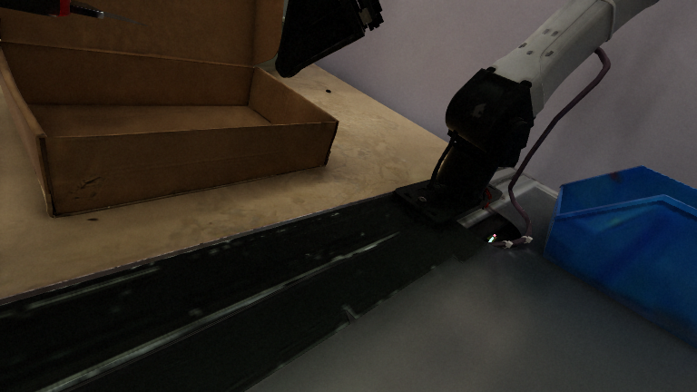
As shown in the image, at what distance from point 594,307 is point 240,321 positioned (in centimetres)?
34.8

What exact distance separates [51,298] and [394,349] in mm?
203

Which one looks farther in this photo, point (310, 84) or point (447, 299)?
point (310, 84)

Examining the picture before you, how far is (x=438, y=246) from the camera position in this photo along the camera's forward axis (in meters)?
0.326

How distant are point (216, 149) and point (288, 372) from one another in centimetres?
19.3

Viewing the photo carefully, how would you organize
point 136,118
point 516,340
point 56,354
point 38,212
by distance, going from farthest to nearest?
point 136,118 > point 516,340 > point 38,212 > point 56,354

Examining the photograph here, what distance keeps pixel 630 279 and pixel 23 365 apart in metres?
0.486

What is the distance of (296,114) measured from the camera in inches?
16.53

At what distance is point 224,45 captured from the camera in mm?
418

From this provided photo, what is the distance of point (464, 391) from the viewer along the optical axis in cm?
20.1

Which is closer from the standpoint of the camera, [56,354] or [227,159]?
[56,354]

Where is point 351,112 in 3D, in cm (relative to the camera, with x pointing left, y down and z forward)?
(-0.6, -17.0, 64.0)

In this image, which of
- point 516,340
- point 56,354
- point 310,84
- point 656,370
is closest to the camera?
point 56,354

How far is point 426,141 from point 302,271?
0.465 metres

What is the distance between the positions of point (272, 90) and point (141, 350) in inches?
14.27

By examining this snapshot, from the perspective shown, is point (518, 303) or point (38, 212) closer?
point (38, 212)

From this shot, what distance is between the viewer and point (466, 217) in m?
0.399

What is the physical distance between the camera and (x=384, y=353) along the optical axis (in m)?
0.206

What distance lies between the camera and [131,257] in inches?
8.35

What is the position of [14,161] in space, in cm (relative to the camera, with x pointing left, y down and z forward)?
(26.5, -2.7, 25.0)

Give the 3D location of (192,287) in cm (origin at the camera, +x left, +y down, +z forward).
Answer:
(10.1, 5.9, 20.5)

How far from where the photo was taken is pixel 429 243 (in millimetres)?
325

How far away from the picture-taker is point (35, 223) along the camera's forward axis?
0.691 ft
